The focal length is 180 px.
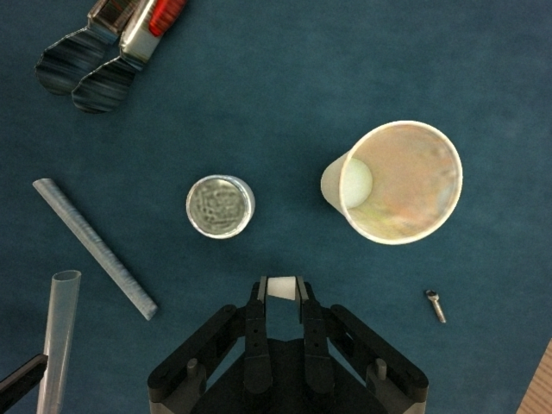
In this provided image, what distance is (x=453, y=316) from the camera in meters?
0.22

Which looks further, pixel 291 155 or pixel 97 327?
pixel 97 327

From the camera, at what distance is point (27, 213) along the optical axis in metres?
0.20

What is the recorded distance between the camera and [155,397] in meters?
0.08

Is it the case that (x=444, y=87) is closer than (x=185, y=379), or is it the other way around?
(x=185, y=379)

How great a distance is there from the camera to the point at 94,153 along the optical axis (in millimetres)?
191

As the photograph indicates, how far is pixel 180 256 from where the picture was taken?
0.21 m

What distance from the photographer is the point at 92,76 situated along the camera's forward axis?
5.92 inches

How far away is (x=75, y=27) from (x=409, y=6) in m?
0.32

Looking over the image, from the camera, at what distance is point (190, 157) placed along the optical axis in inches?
7.55

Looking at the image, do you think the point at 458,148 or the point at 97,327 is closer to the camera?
the point at 458,148

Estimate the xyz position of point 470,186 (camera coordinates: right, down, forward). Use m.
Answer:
(0.212, -0.022, 0.196)

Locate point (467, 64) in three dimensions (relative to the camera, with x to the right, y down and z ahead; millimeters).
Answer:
(191, -142, 179)

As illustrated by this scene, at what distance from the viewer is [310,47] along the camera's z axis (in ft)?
0.58

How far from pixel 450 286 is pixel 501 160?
149 mm

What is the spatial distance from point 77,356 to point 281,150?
0.36 meters

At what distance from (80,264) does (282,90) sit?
11.77 inches
